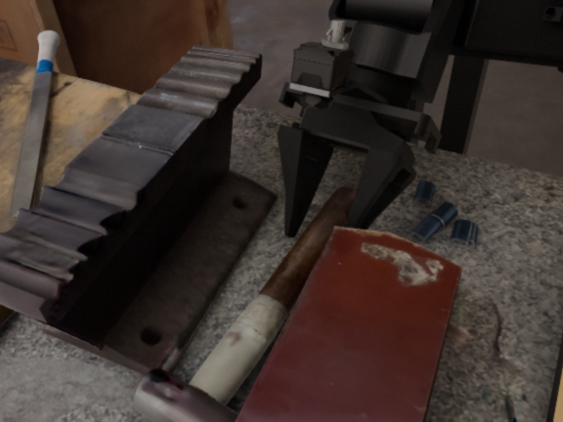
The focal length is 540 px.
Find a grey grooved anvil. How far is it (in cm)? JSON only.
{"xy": [170, 195], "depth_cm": 37.3}
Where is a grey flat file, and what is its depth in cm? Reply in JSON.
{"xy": [29, 175], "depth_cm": 55.8}
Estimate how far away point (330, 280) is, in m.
0.303
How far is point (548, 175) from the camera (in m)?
0.442
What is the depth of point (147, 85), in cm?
199.7
